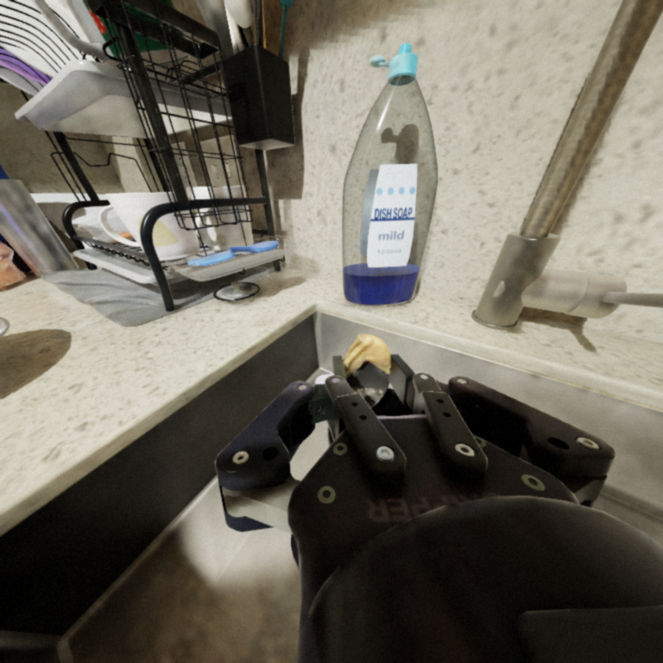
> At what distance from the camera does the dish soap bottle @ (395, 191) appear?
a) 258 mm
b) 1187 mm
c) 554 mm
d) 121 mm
a)
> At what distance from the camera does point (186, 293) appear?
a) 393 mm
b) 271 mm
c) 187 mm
a)
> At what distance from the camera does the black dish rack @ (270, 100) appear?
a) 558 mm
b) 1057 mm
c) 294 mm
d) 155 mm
c)
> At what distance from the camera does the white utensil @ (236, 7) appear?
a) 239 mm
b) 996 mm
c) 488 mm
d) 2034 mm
a)
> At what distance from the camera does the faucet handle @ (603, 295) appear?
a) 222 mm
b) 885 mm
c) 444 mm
a)
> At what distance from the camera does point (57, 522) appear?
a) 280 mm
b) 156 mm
b)
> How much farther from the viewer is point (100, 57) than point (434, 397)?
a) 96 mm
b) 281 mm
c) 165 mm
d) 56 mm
c)
